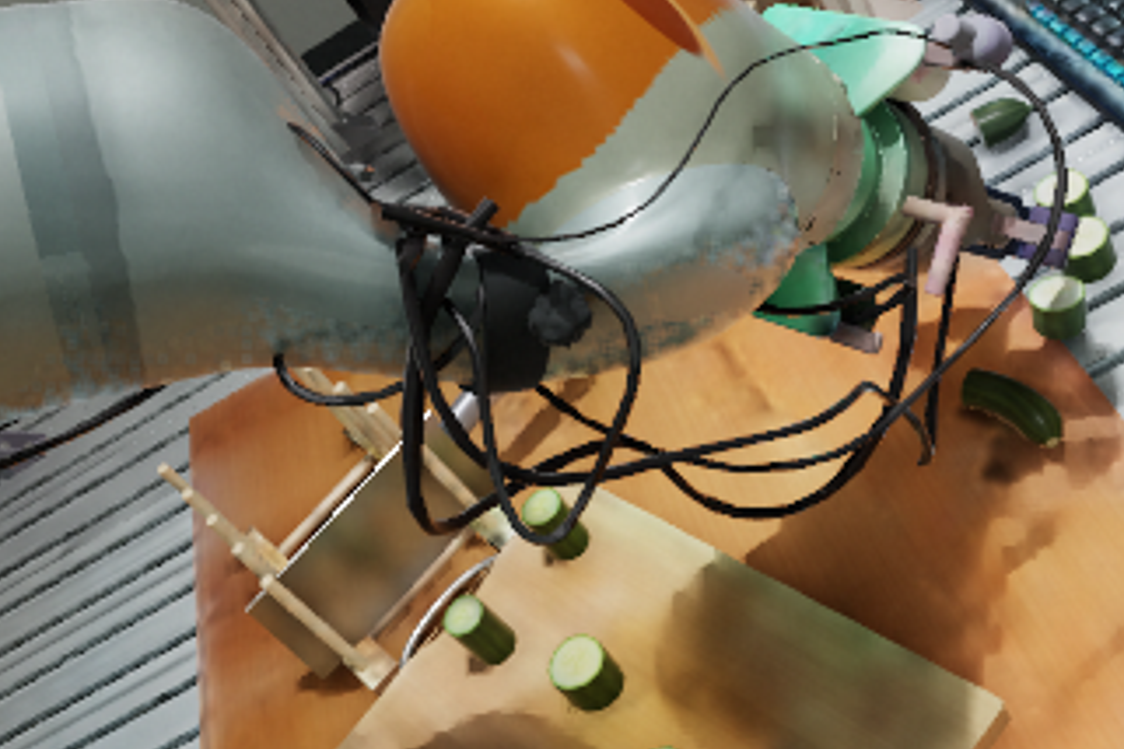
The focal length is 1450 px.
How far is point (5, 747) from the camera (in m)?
1.072
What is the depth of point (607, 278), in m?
0.481
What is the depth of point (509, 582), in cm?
89.8
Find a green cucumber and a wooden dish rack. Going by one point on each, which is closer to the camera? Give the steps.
Green cucumber: at (1024, 414), depth ≈ 78.2 cm
Wooden dish rack: at (379, 670), depth ≈ 91.0 cm
Compare the depths: 78.2 < 91.0
Closer to the camera: green cucumber
